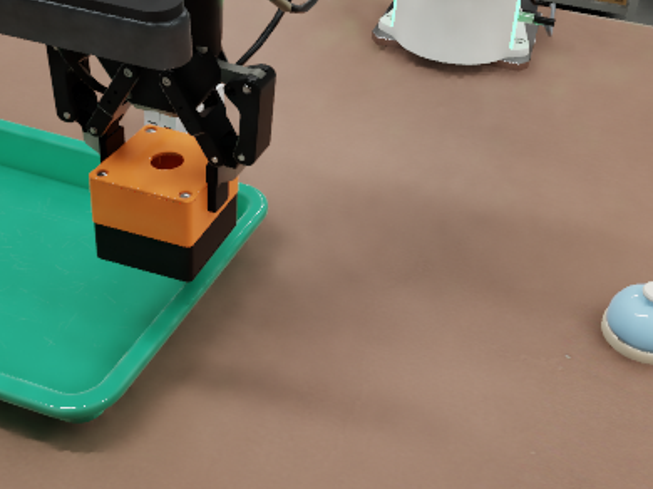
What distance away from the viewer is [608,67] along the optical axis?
1.041 meters

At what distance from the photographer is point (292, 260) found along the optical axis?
0.718 meters

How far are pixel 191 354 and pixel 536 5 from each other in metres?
0.785

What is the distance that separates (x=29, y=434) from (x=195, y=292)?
0.446 ft

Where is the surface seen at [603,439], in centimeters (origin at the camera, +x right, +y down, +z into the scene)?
(18.6, 13.0, 58.0)

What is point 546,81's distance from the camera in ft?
3.288

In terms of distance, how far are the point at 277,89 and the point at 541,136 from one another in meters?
0.290

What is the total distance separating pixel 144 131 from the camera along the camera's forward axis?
618mm

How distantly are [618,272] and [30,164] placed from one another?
0.518 metres

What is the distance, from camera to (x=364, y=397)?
604 millimetres

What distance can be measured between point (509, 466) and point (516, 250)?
230mm

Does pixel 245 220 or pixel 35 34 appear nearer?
pixel 35 34

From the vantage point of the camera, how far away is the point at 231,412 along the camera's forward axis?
590 millimetres

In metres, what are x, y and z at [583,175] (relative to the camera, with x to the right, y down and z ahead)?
(0.254, -0.068, 0.842)

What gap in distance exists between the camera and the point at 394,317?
2.192 feet

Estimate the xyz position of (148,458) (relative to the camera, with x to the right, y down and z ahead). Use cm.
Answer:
(-10.8, 13.0, 56.0)

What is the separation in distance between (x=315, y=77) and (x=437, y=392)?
0.477 metres

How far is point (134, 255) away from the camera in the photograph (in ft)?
1.939

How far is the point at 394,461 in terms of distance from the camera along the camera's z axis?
56.2 centimetres
